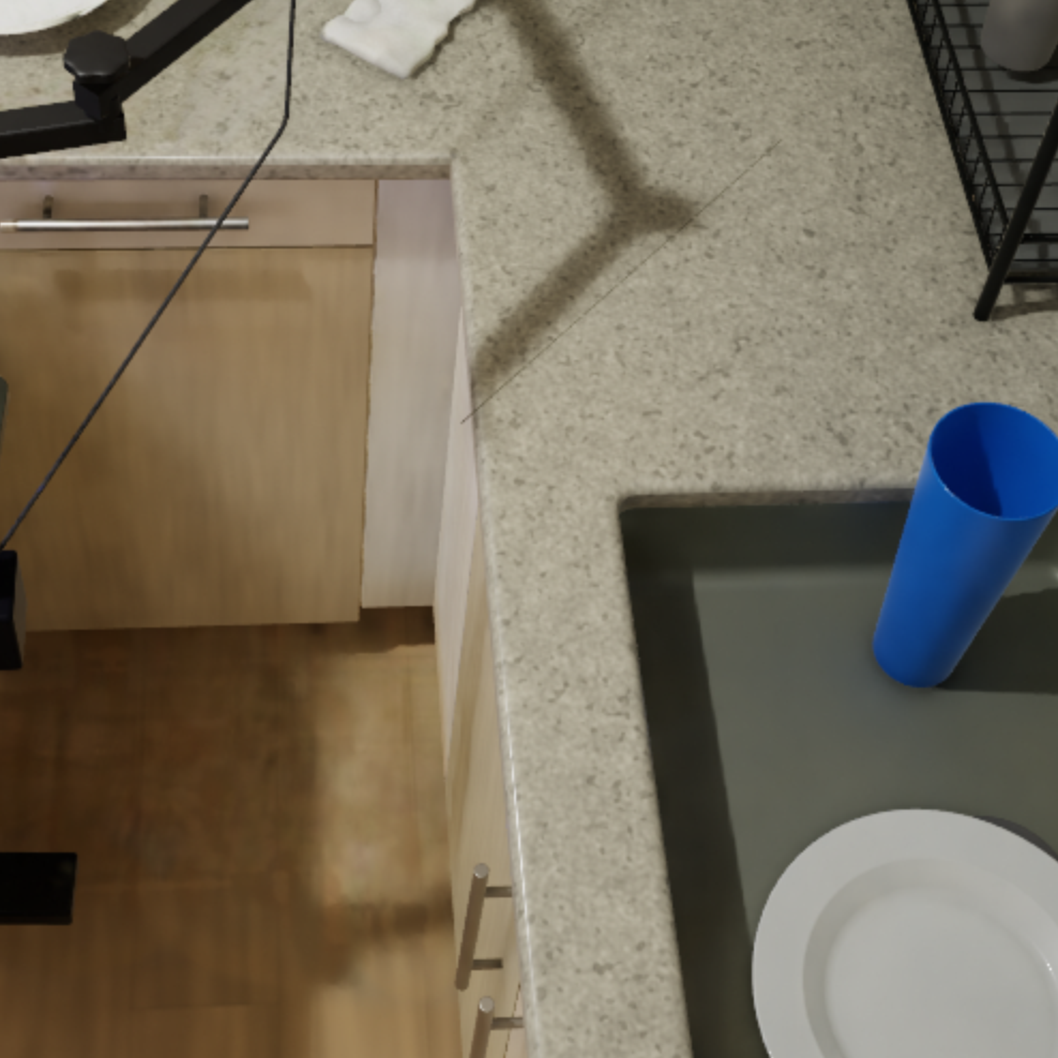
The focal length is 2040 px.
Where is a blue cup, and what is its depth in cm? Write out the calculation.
Location: (969, 547)
Edge pixels: (906, 519), (1016, 573)
Apparent size = sqrt((1016 - 906)^2 + (573 - 519)^2) = 123 px
Real size: about 8.0 cm
Depth = focal length * real size / apparent size = 2040 * 8.0 / 123 = 132.7 cm
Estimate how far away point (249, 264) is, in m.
1.803
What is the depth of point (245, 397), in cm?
195.2
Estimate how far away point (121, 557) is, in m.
2.152
